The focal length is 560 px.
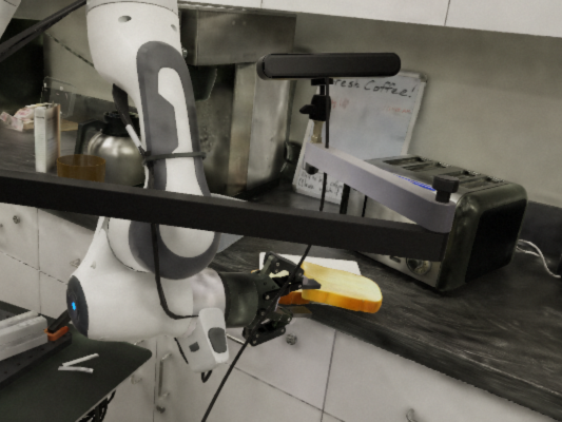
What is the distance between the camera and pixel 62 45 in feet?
6.51

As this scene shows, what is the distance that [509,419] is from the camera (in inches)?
32.32

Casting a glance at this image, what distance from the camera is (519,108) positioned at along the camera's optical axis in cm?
127.9

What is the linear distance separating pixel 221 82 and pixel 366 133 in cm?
39.1

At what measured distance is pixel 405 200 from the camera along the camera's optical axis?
1.705 feet

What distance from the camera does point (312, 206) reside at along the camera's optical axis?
1.42 metres

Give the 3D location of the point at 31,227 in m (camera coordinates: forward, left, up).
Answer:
(1.348, 0.609, -0.040)

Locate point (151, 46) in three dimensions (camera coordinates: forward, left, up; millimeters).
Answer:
(604, 141, 178)

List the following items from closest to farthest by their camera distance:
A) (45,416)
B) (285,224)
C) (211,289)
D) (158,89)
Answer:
(285,224), (158,89), (211,289), (45,416)

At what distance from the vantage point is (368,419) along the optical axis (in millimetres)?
950

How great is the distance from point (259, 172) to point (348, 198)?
364mm

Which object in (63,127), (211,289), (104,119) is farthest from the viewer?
(63,127)

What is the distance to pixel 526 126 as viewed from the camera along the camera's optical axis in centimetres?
127.9

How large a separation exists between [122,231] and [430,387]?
21.57 inches

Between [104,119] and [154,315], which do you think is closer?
[154,315]

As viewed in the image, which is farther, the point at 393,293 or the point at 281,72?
the point at 393,293

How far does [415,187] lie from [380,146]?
0.90 metres

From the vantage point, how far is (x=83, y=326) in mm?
612

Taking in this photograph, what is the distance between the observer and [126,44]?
61.4 centimetres

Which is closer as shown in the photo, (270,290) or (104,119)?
(270,290)

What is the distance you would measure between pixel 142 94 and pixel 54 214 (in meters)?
0.79

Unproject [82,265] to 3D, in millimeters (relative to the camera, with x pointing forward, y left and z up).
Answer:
(633, 226, -62)

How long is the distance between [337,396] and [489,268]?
377 millimetres
